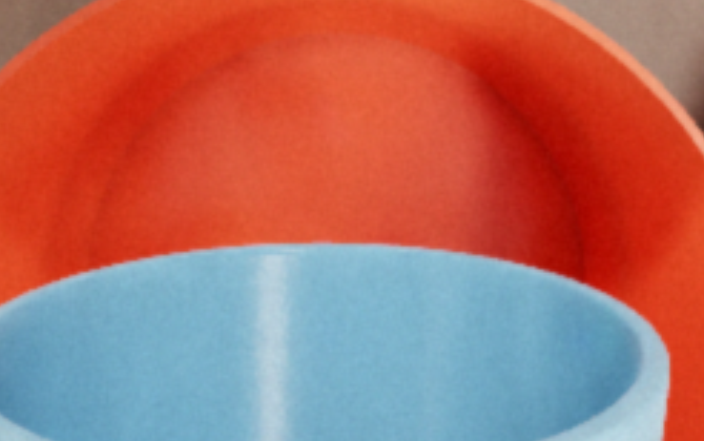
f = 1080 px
For this photo, is the point at (x=570, y=293) or the point at (x=344, y=430) closer to the camera?
(A) the point at (x=344, y=430)
(B) the point at (x=570, y=293)

B

how far the point at (x=281, y=87) from the point at (x=216, y=227)
(A) 5.0cm
(B) 10.9cm
(C) 23.9cm
(D) 52.4cm

A

Is the point at (x=281, y=87) at a shallower depth than the point at (x=382, y=425)?
(A) No
(B) Yes

A

The point at (x=296, y=253) is it farther from camera than the point at (x=216, y=227)?
(A) No
(B) Yes

A

